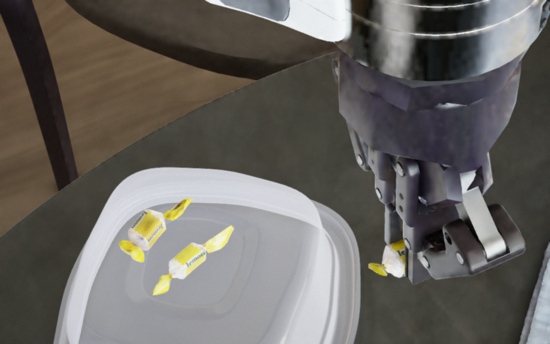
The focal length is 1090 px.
1. What's the depth to pixel (46, 262)?
27.2 inches
2. How far into the scene is the sweet near (391, 261), counting from the camera?
21.5 inches
3. If I'm looking through this camera, how far away is pixel (20, 122)?
69.0 inches
4. Camera-wise, pixel (72, 6) or pixel (226, 109), which is closer?
pixel (226, 109)
5. Q: distance between pixel (123, 16) and the sweet near (391, 261)?
29.3 inches
6. closest to cam between pixel (188, 72) and pixel (123, 16)?
pixel (123, 16)
7. How far are pixel (46, 262) and pixel (188, 72) from each other?
43.9 inches
8. i need the depth for pixel (357, 228)
26.9 inches
